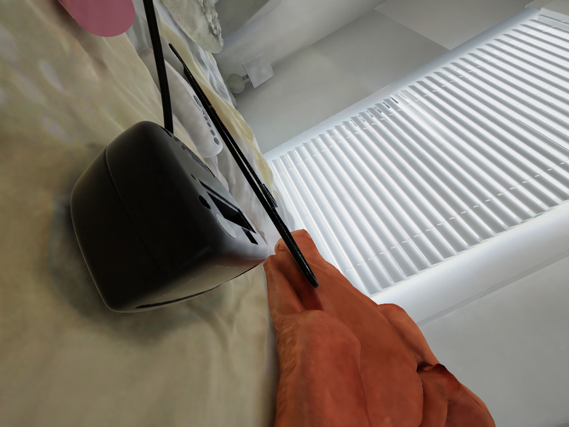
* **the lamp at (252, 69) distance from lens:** 186.5 cm
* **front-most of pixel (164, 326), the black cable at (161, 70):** pixel (164, 326)
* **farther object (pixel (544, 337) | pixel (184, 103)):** pixel (544, 337)
